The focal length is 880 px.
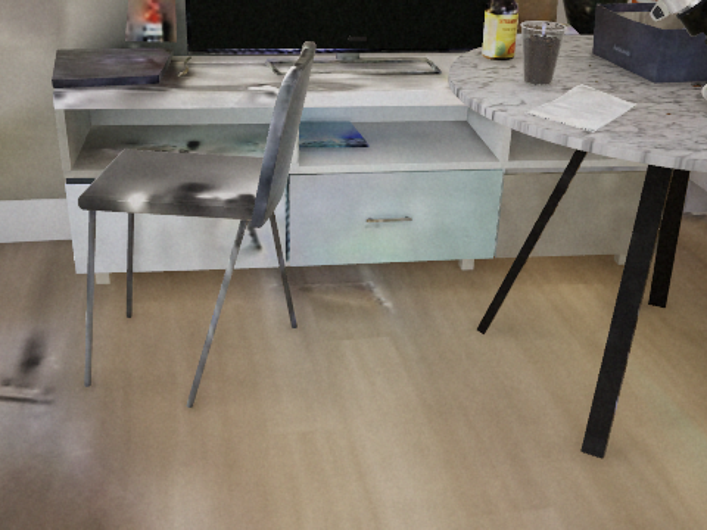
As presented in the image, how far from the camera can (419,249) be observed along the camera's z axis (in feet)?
8.38

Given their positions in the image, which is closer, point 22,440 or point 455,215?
point 22,440

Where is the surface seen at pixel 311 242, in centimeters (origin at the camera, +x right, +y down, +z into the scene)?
(-11.9, -6.5, 248.8)

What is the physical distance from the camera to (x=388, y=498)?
180.5 centimetres

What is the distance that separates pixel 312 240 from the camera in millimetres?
2487

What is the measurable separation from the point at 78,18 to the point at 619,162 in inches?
64.11

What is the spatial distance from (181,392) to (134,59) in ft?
3.14

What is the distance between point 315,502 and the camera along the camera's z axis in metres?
1.79

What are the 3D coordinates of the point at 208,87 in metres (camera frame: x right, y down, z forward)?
(-0.378, -0.463, 2.297)

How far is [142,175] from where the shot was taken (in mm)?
2043

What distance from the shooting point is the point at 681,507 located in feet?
5.94

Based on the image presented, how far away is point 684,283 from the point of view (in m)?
2.73

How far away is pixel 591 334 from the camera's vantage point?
2.42 metres

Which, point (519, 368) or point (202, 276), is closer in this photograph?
point (519, 368)

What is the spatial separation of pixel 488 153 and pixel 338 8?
1.940 feet

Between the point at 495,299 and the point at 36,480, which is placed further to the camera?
the point at 495,299

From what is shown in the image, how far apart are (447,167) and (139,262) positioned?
896 millimetres
